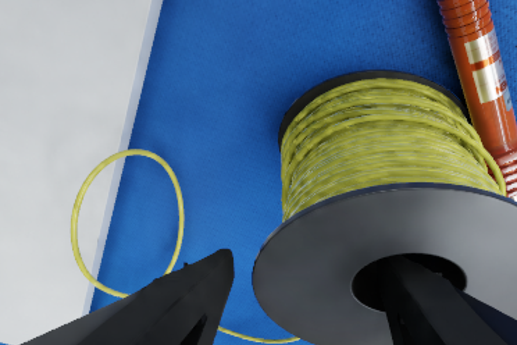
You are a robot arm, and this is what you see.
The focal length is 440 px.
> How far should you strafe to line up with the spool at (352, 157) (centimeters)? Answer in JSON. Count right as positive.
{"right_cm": 1.5}
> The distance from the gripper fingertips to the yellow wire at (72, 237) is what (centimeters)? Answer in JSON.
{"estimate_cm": 10.6}
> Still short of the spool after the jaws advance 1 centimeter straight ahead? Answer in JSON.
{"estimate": true}
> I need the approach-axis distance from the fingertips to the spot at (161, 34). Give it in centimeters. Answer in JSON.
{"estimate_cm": 8.8}
